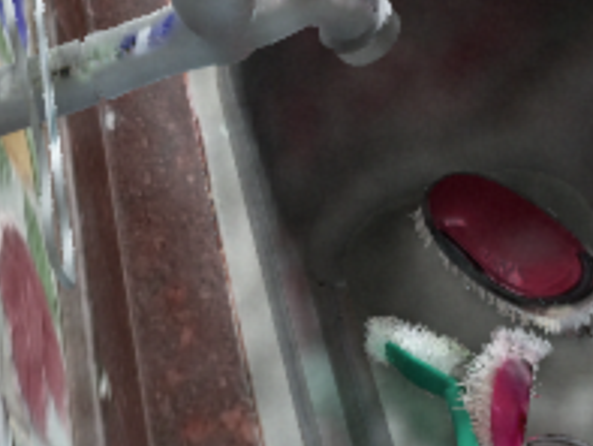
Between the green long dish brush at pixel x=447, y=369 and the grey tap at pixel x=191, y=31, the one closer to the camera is the grey tap.
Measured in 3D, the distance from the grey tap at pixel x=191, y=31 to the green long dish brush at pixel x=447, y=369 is 425 mm.
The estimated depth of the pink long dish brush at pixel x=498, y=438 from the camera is 764 mm.
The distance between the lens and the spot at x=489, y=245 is 830 mm.
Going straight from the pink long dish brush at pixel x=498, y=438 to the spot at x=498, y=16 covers 264 mm.
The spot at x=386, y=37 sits 445 mm from the camera.
